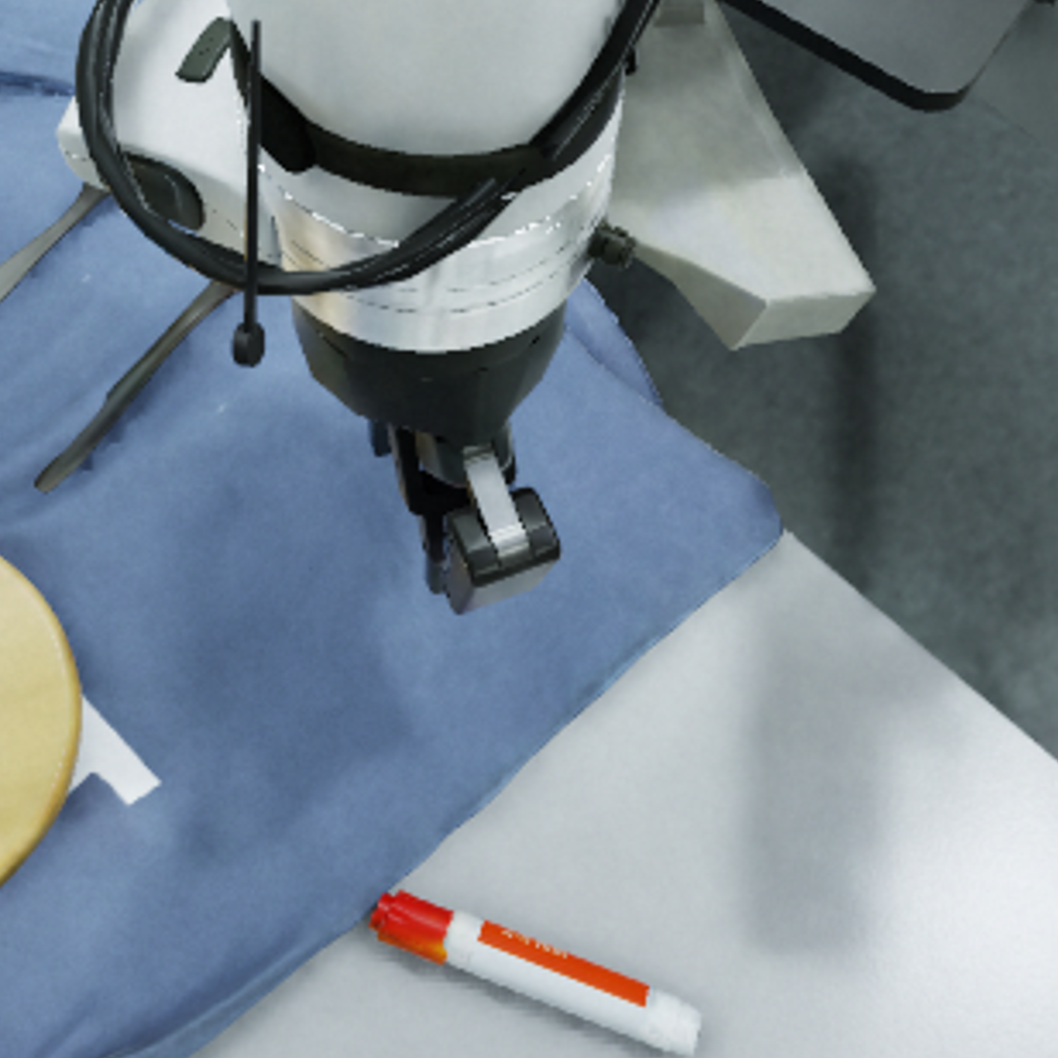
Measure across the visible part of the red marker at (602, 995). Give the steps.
Physical size ≈ 9.3 cm
Endpoints: (447, 933), (696, 1033)
Size in pixels = sqrt((696 - 447)^2 + (1033 - 933)^2) = 268 px
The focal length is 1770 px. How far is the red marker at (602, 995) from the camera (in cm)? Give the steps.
Depth = focal length * physical size / size in pixels = 1770 * 9.3 / 268 = 61.4 cm
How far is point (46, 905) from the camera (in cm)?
62.5
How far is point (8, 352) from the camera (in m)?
0.721
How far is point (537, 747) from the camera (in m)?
0.669
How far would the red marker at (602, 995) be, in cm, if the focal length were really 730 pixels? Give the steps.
Depth = focal length * physical size / size in pixels = 730 * 9.3 / 268 = 25.3 cm
